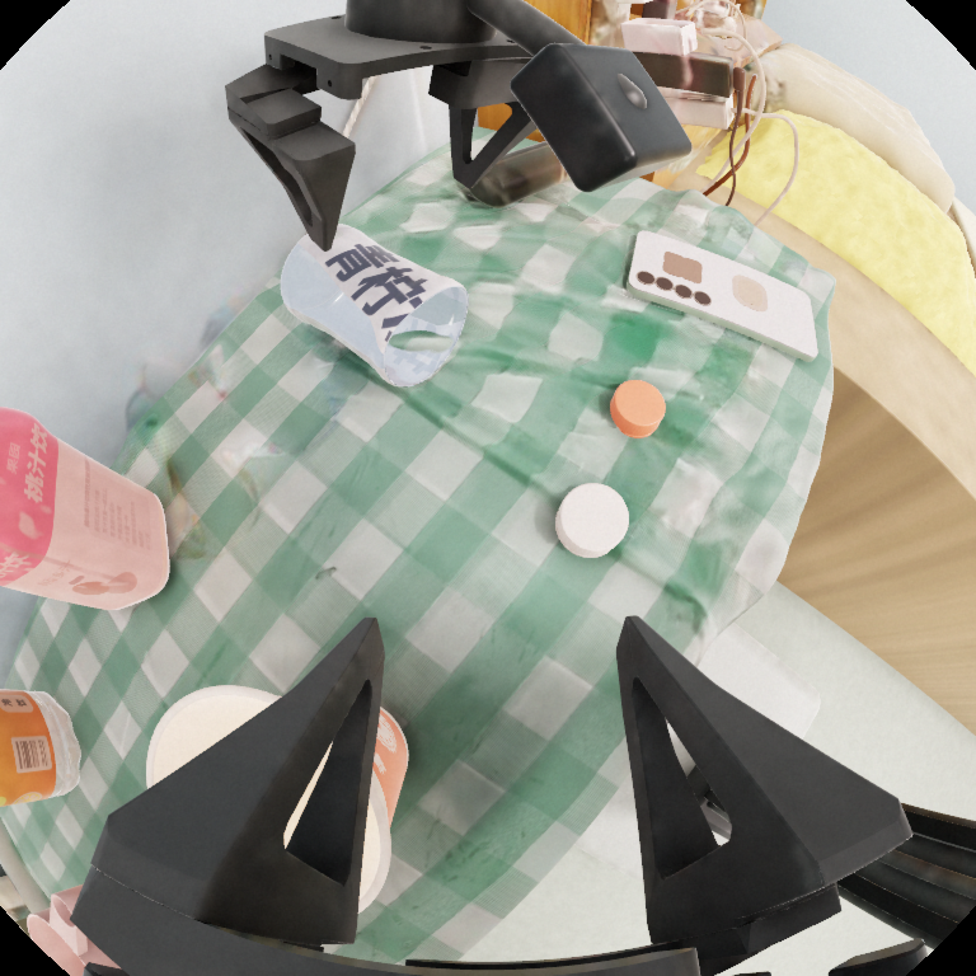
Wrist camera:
In the gripper's frame, the white rectangular slab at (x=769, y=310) sits relative to its pointing line, up or down, at 6.3 cm up.
For the fingertips to be even with the white rectangular slab, the arm must advance 23.9 cm.
For the fingers to line up with the white rectangular slab, the hand should shift 21.7 cm right.
